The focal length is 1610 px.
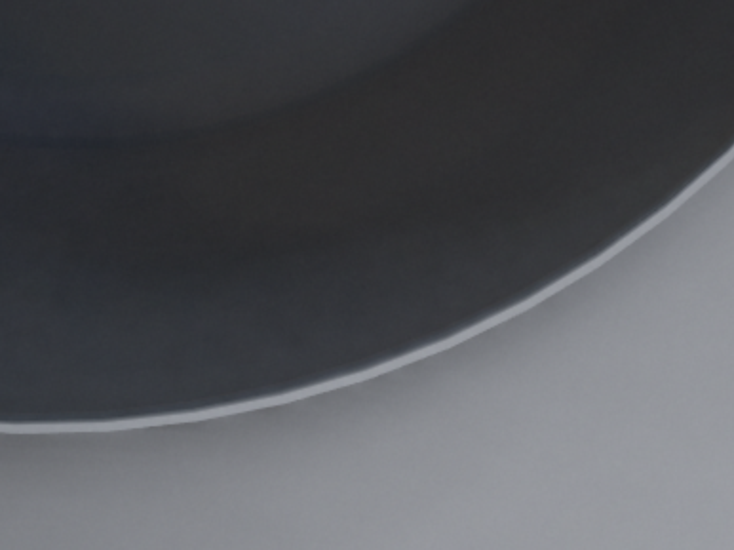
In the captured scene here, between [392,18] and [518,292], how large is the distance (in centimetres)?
4.8

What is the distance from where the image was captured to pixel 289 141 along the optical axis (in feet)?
0.653

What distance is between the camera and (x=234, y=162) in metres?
0.198

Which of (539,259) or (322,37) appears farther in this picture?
(322,37)

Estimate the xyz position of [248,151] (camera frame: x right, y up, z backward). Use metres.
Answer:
(-0.014, 0.015, -0.199)

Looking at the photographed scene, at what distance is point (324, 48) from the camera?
0.678 feet

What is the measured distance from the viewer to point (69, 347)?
0.180 m

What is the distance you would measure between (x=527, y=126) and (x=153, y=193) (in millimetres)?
46

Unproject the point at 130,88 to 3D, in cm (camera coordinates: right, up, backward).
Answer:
(-3.0, 2.3, -20.6)

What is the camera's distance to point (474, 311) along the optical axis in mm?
176

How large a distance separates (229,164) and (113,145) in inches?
0.62

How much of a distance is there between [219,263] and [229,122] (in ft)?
0.082

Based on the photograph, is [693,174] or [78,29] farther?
[78,29]

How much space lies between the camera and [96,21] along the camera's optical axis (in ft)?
0.686

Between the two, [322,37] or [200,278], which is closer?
[200,278]

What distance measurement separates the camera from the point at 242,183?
195 mm

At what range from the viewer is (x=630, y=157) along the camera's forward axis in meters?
0.182

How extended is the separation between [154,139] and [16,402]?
0.139 feet

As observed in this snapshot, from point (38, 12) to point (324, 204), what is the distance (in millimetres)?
48

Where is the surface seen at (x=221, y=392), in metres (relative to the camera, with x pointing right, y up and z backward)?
(-0.016, -0.013, -0.175)

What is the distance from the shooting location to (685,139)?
18.1 centimetres
